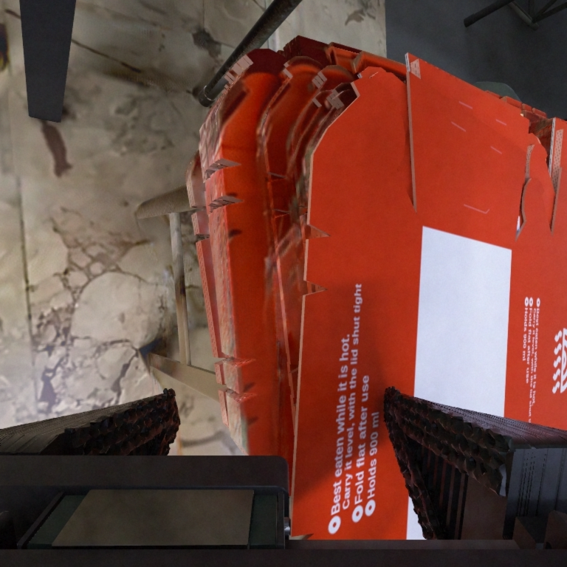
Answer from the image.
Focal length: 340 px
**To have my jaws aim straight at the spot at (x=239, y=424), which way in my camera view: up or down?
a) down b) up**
a

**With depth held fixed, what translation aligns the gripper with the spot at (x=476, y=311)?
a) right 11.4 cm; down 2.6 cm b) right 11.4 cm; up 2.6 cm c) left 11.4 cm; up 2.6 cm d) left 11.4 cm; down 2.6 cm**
b

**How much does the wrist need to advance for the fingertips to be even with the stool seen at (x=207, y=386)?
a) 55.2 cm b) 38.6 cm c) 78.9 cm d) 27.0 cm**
d

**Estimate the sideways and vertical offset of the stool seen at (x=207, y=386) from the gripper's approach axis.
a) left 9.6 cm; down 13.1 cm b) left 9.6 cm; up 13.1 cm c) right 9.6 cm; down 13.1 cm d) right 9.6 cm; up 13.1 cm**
a

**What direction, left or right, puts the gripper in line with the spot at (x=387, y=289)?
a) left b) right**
b

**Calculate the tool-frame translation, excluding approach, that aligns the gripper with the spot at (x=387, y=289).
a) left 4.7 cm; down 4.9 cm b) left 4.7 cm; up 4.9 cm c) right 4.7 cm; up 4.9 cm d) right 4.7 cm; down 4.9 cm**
c

